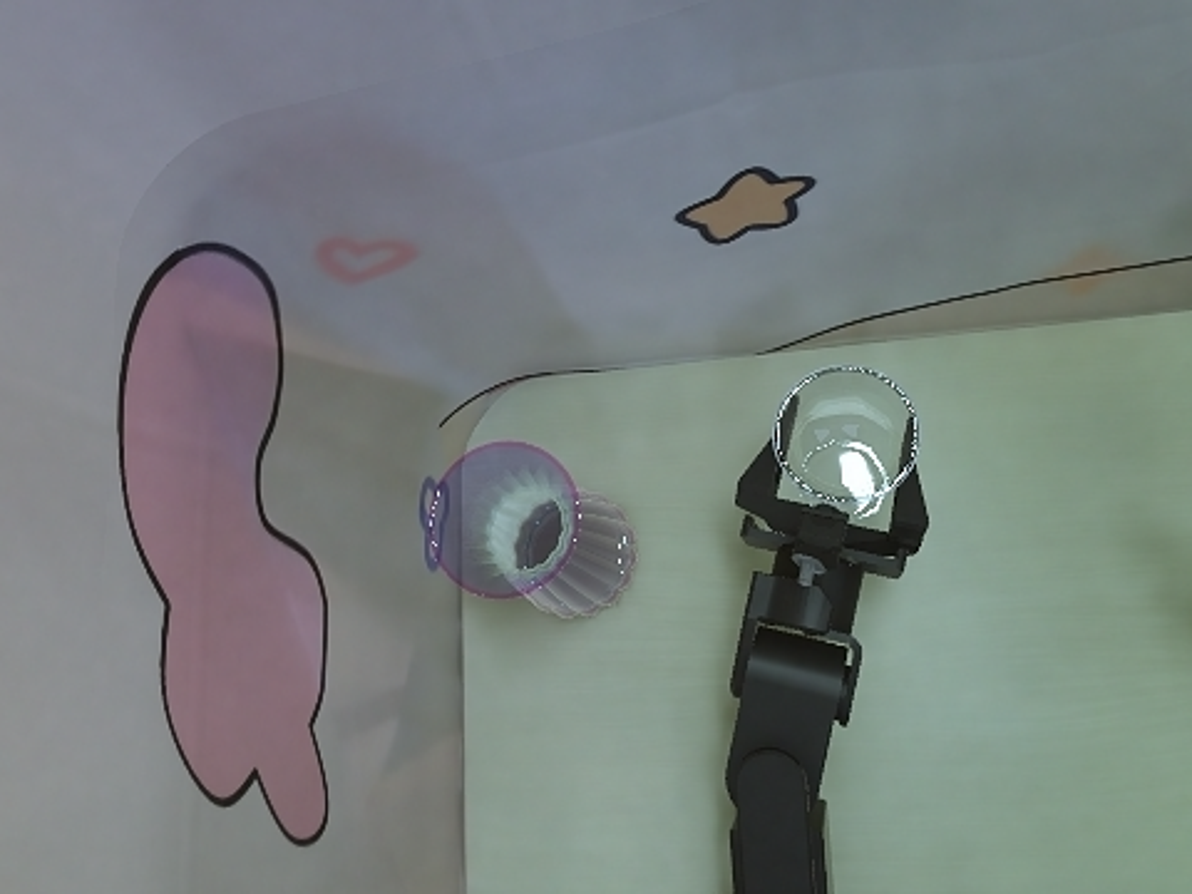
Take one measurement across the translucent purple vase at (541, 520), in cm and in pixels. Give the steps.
Physical size ≈ 9.4 cm
Edges: (484, 598), (573, 479)
Size in pixels = √((573 − 484)² + (598 − 479)²) = 149 px
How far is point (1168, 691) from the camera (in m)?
0.746
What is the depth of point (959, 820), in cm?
75.6
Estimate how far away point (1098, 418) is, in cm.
79.5
